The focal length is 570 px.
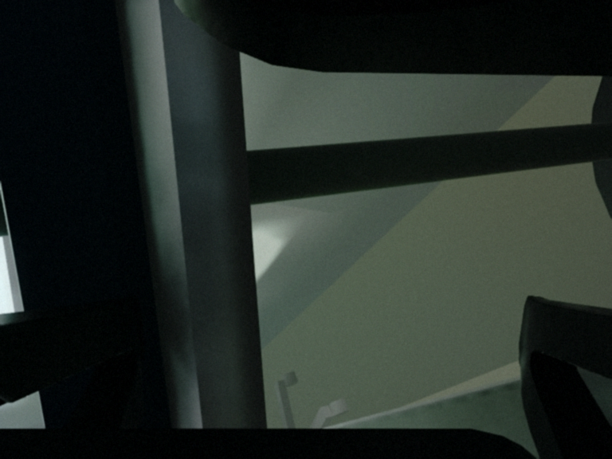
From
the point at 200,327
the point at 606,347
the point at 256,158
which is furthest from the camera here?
the point at 256,158

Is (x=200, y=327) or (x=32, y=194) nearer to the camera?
(x=200, y=327)

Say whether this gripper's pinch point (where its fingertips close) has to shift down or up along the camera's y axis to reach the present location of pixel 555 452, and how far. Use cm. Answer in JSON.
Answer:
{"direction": "down", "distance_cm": 1.7}

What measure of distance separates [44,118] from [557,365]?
133mm

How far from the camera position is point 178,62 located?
0.094 m

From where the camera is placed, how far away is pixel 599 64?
20mm

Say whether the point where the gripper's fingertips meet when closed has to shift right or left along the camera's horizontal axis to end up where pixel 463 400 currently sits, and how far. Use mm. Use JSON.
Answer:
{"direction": "right", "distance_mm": 59}

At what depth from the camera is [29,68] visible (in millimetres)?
154

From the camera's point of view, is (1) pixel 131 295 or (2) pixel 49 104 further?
(2) pixel 49 104

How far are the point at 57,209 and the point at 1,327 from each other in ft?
0.325

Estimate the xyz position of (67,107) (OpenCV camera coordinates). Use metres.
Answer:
(-0.052, -0.026, 0.124)

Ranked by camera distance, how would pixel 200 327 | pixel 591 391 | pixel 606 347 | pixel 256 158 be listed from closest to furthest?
pixel 606 347 < pixel 200 327 < pixel 591 391 < pixel 256 158

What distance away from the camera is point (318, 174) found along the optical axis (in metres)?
0.440

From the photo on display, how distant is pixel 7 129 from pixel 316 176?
256 millimetres

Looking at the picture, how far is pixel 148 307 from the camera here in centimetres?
11.6

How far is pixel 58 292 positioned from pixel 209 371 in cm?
9.4

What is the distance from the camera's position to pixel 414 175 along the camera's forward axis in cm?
48.9

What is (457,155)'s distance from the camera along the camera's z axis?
0.505 meters

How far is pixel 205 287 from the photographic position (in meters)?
0.104

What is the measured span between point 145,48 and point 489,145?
471 mm

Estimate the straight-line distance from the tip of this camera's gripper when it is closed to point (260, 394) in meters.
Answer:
0.019

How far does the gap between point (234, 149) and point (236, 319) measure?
0.032 meters

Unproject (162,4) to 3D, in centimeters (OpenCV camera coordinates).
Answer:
(-2.3, -3.6, 9.1)

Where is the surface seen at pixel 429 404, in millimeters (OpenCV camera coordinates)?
(54, 77, 252)

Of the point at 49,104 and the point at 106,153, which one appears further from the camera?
the point at 49,104

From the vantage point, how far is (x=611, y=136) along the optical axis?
606 millimetres

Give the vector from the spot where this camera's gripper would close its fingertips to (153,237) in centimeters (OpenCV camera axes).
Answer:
(-3.5, -1.8, 0.1)
